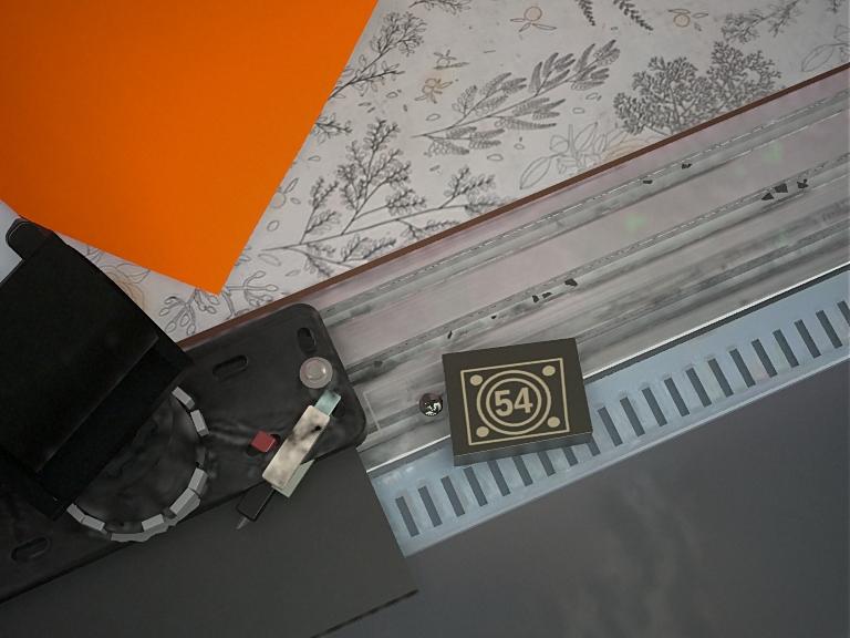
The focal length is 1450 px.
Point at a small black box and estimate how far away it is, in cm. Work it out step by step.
Pixel: (524, 409)
Edges: (447, 410), (585, 393)
Apparent span = √((585 − 447)² + (410 − 393)²) = 139 px
True span ≈ 6.0 cm
Distance from the camera = focal length × true span / apparent span = 1450 × 6.0 / 139 = 62.6 cm
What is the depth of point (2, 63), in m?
0.726
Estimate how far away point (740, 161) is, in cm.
68.7
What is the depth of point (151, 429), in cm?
57.1
